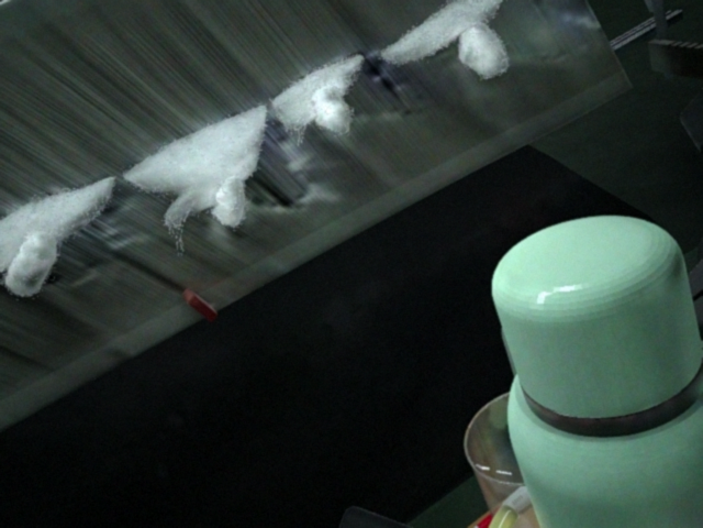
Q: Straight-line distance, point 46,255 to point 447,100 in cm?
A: Close to 33.8 centimeters.
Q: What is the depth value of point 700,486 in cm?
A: That's 20.2 centimeters.
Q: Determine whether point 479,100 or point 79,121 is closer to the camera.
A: Point 79,121 sits closer.
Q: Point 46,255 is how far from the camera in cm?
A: About 42.8 centimeters from the camera.
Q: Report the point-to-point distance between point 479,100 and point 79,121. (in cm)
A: About 32.5 centimeters, straight-line.
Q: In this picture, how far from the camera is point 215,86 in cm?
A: I'd estimate 47.5 centimeters.
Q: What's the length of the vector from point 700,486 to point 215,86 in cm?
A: roughly 39.9 centimeters
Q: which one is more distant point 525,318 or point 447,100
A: Point 447,100 lies farther out.
